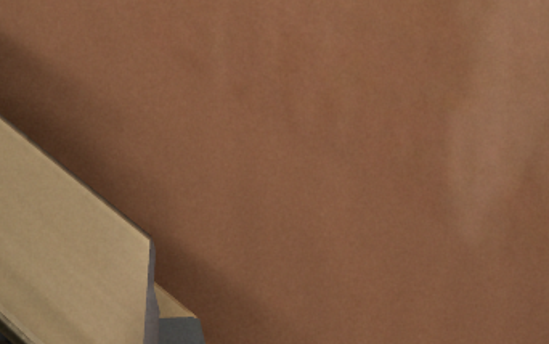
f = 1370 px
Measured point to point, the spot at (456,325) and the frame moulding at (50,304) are 2.6 in apart.
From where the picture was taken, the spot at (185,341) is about 9.5 in away.
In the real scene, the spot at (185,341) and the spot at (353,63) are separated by 2.7 in, point to point.
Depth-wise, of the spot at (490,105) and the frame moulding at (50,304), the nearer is the spot at (490,105).
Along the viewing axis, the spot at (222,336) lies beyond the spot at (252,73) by 2.6 in.
